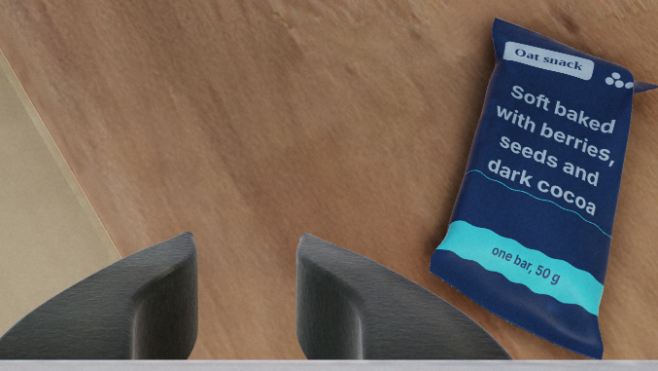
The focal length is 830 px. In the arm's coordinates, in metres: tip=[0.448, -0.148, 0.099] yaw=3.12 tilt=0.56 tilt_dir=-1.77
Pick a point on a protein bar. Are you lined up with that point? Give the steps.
Protein bar: at (528, 159)
Where the gripper would land: (217, 351)
Gap right in the picture ~ 0.105 m
Gap up in the picture ~ 0.065 m
Picture right, in the arm's axes = (cos(yaw), sin(yaw)) = (cos(3.12), sin(3.12)) = (-1.000, 0.022)
Picture up, in the arm's axes = (-sin(yaw), cos(yaw)) = (-0.022, -1.000)
Move = gap right * picture right + gap up * picture up = 0.105 * (-1.000, 0.022) + 0.065 * (-0.022, -1.000) = (-0.106, -0.063) m
Goal = tip + move = (0.448, -0.148) + (-0.106, -0.063) = (0.342, -0.211) m
Length of the move = sqrt((-0.106)**2 + (-0.063)**2) = 0.123 m
Lined up (within 0.02 m)? 0.123 >= 0.02, so no
